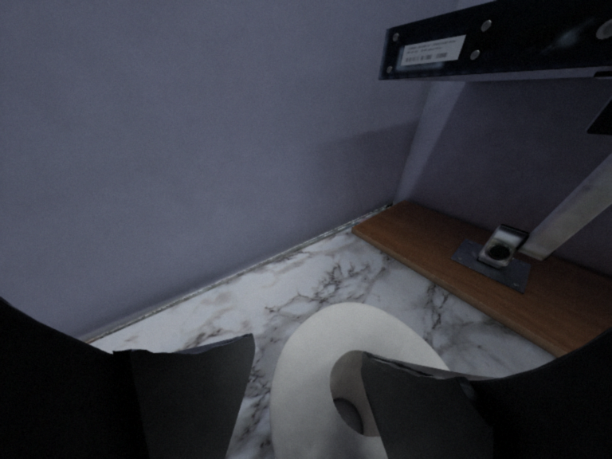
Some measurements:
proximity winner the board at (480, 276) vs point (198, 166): point (198, 166)
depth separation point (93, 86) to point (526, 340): 3.3 inches
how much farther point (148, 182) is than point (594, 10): 3.7 inches
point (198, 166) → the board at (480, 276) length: 17.9 inches
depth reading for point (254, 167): 10.6 inches
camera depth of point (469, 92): 14.5 inches
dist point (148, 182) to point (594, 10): 14.7 inches
